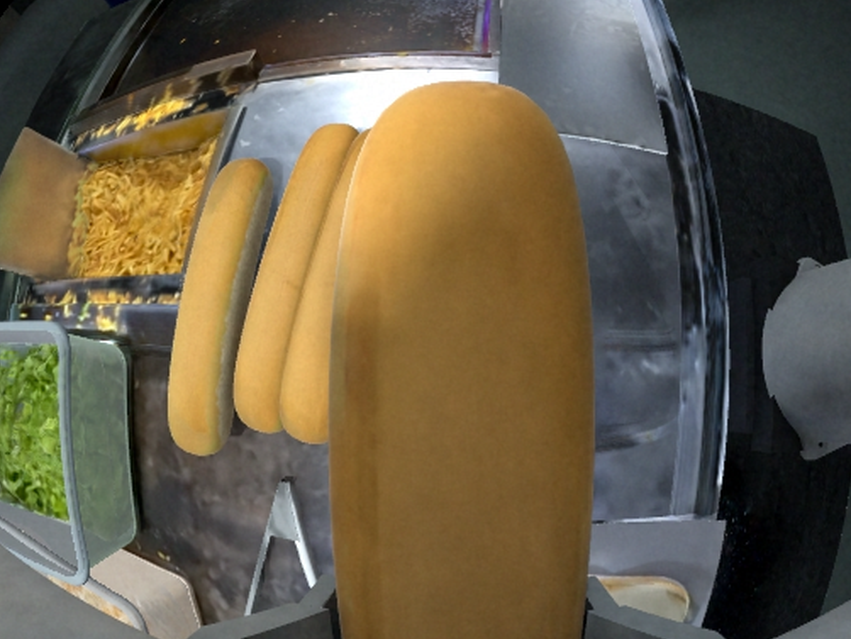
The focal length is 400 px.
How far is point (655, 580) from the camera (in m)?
0.242
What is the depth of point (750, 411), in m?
0.288
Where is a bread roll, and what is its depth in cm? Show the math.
Pixel: (429, 192)
Endpoints: (328, 390), (595, 390)
Size in pixels = 595 - 328 = 267 px
Physical size ≈ 4.0 cm
Depth = focal length × physical size / size in pixels = 400 × 4.0 / 267 = 6.0 cm
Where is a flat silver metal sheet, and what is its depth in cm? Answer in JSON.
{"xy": [556, 29], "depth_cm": 29.0}
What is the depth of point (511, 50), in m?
0.285
